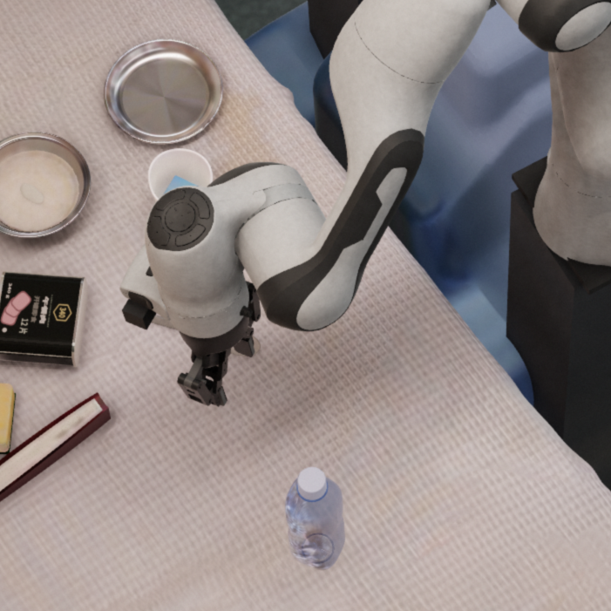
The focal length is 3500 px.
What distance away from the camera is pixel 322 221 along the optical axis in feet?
11.464

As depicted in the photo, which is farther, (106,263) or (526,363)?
(526,363)

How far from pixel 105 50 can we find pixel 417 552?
726 mm

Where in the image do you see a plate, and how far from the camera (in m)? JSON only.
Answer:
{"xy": [187, 97], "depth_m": 4.052}

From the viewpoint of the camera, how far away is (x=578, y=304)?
3979 millimetres

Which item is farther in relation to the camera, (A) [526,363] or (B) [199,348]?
(A) [526,363]

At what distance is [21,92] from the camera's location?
406.5cm

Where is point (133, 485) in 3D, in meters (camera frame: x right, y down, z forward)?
(-0.189, 0.198, 3.848)

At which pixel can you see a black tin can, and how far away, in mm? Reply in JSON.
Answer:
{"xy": [29, 357], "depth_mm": 3889}

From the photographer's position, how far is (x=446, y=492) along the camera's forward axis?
383.1cm

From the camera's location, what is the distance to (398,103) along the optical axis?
3361 millimetres

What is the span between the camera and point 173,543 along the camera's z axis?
3816mm

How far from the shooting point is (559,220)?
12.805 feet

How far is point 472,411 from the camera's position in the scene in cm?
387.1

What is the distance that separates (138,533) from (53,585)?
0.108 metres

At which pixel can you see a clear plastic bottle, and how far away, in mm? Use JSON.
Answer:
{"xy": [314, 525], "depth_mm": 3666}

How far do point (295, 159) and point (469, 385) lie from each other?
347 mm

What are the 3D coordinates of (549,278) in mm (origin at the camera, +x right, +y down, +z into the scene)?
(280, -31, 4013)

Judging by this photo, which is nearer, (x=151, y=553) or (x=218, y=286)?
(x=218, y=286)

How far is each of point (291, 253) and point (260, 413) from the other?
0.459m
